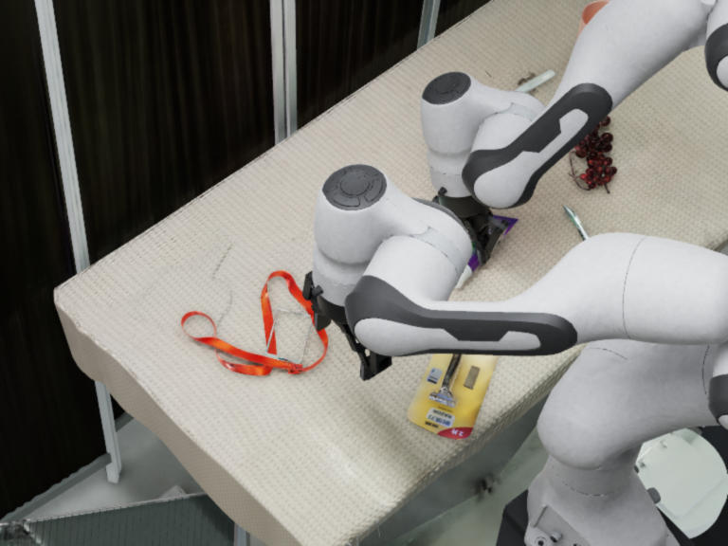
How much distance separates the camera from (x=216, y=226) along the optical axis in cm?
258.5

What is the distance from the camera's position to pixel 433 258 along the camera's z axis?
71.21 inches

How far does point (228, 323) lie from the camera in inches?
97.75

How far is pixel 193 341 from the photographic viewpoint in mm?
2462

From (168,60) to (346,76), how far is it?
620 mm

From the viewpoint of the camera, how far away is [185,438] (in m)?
2.40

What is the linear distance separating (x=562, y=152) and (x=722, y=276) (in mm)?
567

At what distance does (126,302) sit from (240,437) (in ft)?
0.95

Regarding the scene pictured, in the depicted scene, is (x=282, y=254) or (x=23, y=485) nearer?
(x=282, y=254)

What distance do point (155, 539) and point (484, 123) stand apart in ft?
2.76

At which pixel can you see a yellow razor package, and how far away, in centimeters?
(439, 389), 241.0 centimeters

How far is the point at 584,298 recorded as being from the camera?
5.597 ft

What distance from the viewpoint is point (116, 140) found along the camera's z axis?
2464mm

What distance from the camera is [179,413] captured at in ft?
7.84

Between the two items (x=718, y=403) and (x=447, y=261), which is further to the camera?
(x=447, y=261)

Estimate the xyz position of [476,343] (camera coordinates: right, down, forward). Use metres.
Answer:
(0.119, 0.075, 1.758)

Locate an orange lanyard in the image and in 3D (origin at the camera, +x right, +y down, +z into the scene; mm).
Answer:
(293,329), at (-105, 84, 2474)

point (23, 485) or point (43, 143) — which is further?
point (23, 485)

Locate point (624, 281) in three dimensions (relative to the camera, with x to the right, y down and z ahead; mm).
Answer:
(264, 8, 1691)
